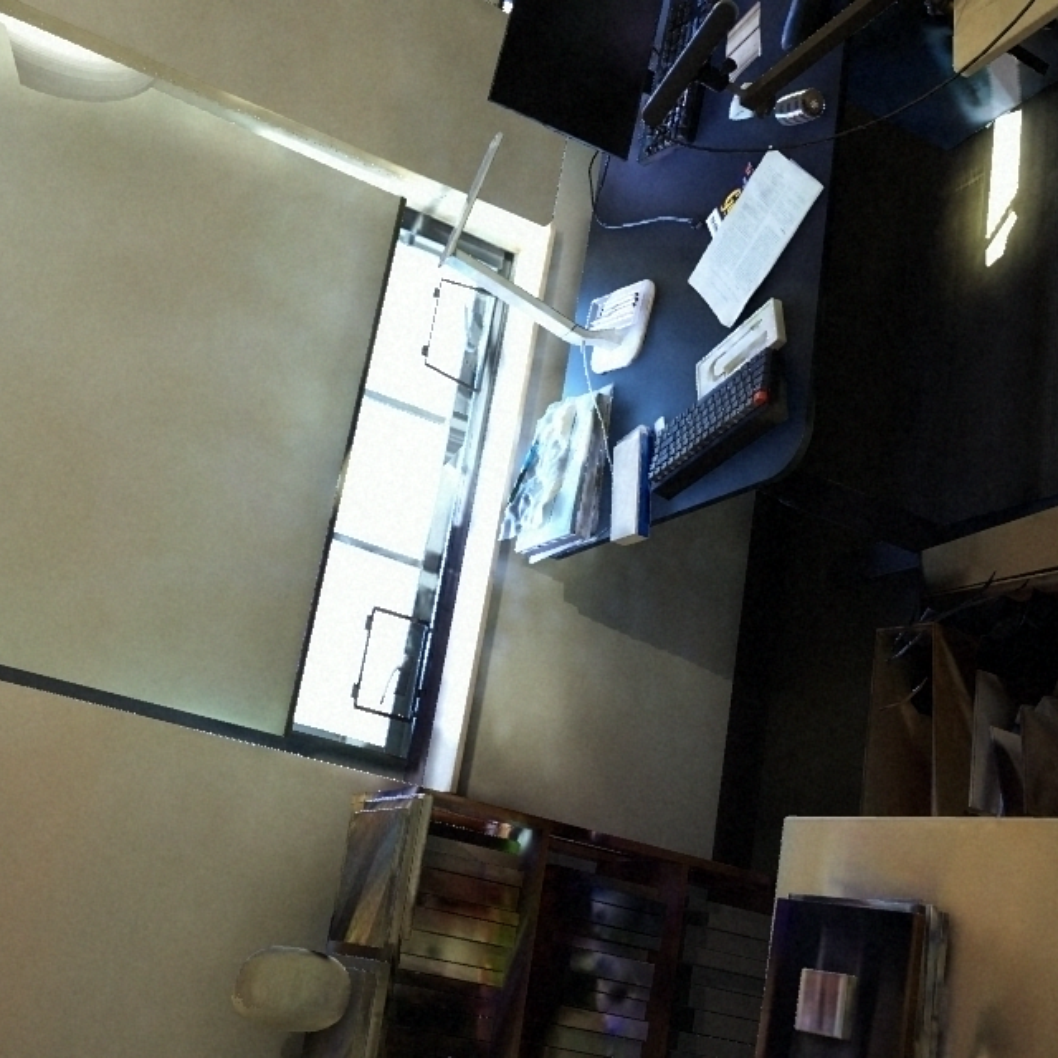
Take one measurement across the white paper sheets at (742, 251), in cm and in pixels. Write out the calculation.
Actual size ≈ 28.1 cm
Edge pixels: (709, 304), (798, 164)
Size in the image = √((798 − 709)² + (304 − 164)²) = 166 px
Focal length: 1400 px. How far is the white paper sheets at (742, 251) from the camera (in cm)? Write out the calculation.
Distance from the camera = focal length × actual size ÷ size in the image = 1400 × 28.1 ÷ 166 = 237.0 cm
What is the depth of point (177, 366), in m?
2.774
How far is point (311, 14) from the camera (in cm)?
300.6
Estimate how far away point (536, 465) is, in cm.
284.1
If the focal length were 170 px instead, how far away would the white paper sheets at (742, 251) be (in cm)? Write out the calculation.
Distance from the camera = focal length × actual size ÷ size in the image = 170 × 28.1 ÷ 166 = 28.8 cm
